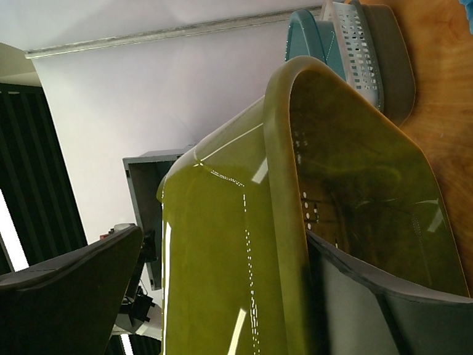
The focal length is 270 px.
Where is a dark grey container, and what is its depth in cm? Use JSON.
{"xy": [394, 81], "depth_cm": 41.3}
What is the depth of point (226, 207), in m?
0.164
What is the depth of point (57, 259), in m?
0.092
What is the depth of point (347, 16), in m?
0.514
